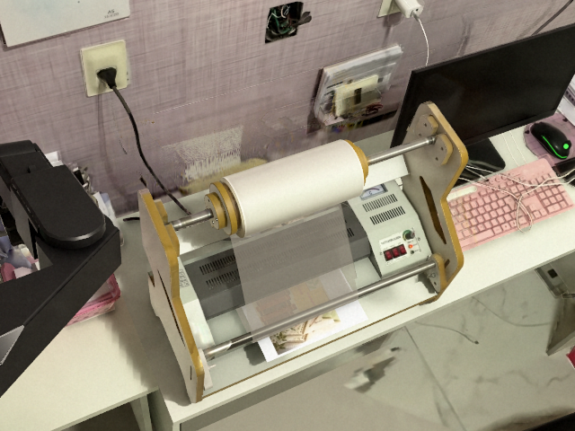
Question: What's the distance to the black power cord at pixel (110, 72) from the camera position (metres)?
Answer: 1.25 m.

Question: Using depth, how far is the wooden-sided roll machine at pixel (441, 161) from the spot at (286, 186) (metres)?
Answer: 0.31 m.

Question: The spot at (534, 77) is how far from the spot at (571, 375) (metres)?
Answer: 1.16 m.

Question: Is the spot at (30, 101) or is the pink keyboard at pixel (487, 215) the farther one from the camera?
Answer: The pink keyboard at pixel (487, 215).

